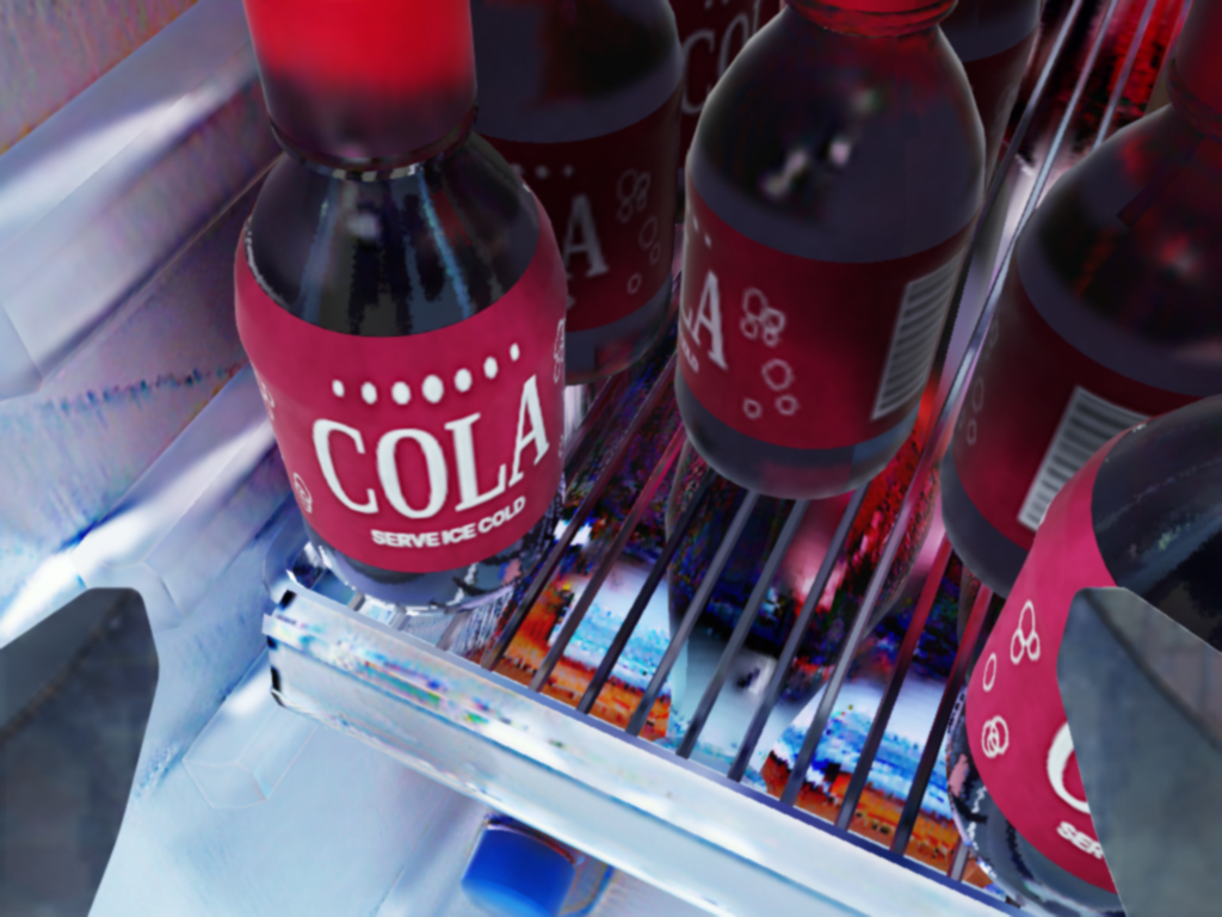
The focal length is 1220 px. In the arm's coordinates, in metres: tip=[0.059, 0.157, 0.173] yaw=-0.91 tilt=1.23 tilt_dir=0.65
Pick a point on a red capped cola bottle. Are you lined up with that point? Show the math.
Red capped cola bottle: at (455, 383)
Going straight down, the gripper lands: below the image
Gap right in the image: about -0.021 m
Gap up in the image: about 0.061 m
Image right, in the arm's axes = (cos(yaw), sin(yaw)) = (cos(-0.91), sin(-0.91)) = (0.614, -0.790)
Image up, in the arm's axes = (-sin(yaw), cos(yaw)) = (0.790, 0.614)
Move = gap right * image right + gap up * image up = -0.021 * (0.614, -0.790) + 0.061 * (0.790, 0.614) = (0.035, 0.054) m
Target = tip + move = (0.059, 0.157) + (0.035, 0.054) = (0.094, 0.211) m
Distance to move = sqrt(0.035^2 + 0.054^2) = 0.064 m
Lined up (within 0.02 m)? 0.064 >= 0.02, so no
